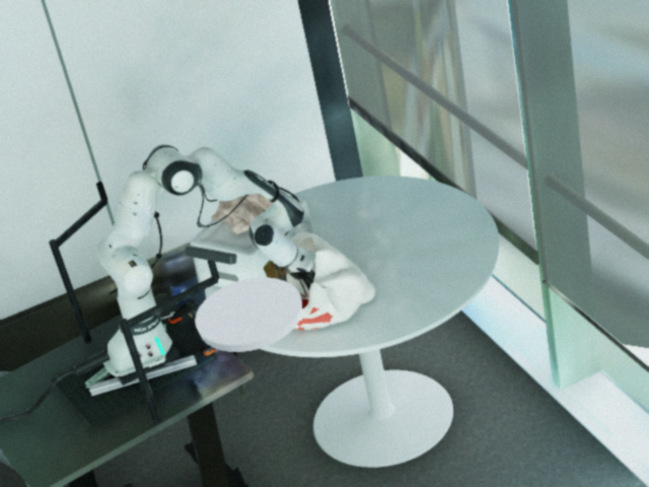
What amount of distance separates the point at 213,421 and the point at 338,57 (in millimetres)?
1872

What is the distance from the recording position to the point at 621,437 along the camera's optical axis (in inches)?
191.61

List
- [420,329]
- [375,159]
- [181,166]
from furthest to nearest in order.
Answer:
[375,159]
[420,329]
[181,166]

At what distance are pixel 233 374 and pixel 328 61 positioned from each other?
75.65 inches

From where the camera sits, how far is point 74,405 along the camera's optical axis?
4.389 meters

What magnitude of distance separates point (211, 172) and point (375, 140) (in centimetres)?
203.4

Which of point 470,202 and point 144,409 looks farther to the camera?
point 470,202

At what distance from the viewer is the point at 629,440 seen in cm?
484.8

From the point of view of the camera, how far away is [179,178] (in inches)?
162.28

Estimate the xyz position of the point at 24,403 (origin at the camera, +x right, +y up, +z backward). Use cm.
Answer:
(-95.2, -50.7, -446.7)

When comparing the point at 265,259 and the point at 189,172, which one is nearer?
the point at 189,172

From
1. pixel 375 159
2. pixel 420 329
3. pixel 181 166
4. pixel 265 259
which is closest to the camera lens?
pixel 181 166

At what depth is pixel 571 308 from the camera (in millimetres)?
4958

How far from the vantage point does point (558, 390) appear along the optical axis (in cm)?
512.7

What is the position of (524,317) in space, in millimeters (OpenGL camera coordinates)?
(785, -288, -5509)

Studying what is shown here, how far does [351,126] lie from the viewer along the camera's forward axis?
19.936 feet

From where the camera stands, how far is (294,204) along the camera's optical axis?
14.412ft

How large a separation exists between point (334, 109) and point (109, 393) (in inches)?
80.03

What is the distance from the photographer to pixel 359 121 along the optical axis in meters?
6.079

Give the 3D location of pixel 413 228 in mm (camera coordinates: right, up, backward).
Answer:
(307, 51, -4862)

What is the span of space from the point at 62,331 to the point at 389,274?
5.766 ft

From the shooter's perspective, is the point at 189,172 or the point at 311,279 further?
the point at 311,279

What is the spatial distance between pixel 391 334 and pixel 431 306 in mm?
173
